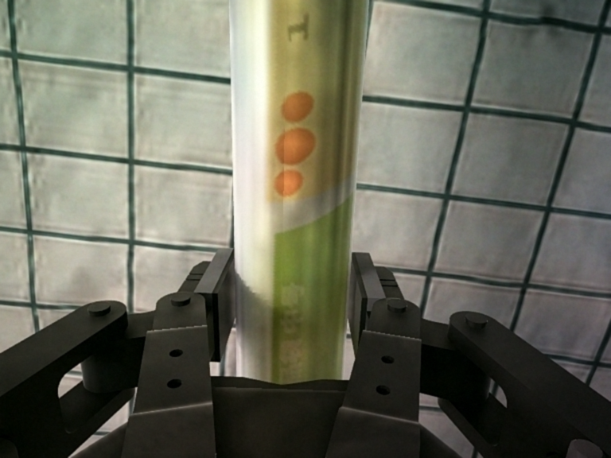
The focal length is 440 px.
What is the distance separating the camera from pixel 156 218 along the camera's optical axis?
0.673 ft

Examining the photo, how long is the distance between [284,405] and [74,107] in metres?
0.169

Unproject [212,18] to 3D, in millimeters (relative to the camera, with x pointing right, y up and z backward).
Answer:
(-37, 85, -179)

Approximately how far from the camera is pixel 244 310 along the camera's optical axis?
0.134m

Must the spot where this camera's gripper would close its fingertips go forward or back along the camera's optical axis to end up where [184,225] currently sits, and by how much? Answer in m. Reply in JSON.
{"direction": "forward", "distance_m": 0.052}

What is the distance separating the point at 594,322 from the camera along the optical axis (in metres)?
0.220

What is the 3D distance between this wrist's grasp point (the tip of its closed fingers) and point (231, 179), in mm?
68

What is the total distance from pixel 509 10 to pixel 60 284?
9.17 inches

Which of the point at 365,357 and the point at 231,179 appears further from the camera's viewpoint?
the point at 231,179

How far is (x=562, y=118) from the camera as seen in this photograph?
19.0cm

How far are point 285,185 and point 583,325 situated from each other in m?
0.188

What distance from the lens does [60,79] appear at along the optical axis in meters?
0.186

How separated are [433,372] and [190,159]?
0.137 m

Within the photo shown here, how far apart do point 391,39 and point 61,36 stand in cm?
13.5

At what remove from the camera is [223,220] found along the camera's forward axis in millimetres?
206

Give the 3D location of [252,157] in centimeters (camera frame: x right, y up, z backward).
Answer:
(-1.4, 1.9, -11.7)

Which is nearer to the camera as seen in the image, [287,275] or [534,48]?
[287,275]

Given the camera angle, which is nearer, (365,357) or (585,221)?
(365,357)

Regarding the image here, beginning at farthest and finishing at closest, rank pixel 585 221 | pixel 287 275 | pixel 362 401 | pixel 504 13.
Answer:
pixel 585 221
pixel 504 13
pixel 287 275
pixel 362 401

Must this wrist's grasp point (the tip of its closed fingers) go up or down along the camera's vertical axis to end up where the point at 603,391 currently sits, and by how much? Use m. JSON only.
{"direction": "down", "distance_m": 0.067}

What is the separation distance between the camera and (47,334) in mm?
97

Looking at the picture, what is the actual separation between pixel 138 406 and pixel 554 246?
7.85 inches

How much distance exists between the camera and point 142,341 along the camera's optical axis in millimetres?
107

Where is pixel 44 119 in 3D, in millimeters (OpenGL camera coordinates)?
(-113, 47, -192)

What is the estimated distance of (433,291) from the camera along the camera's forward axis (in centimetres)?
21.6

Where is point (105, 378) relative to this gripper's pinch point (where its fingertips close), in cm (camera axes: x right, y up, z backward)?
(-4.4, -1.7, 4.7)

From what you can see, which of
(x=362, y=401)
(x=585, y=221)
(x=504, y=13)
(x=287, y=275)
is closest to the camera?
(x=362, y=401)
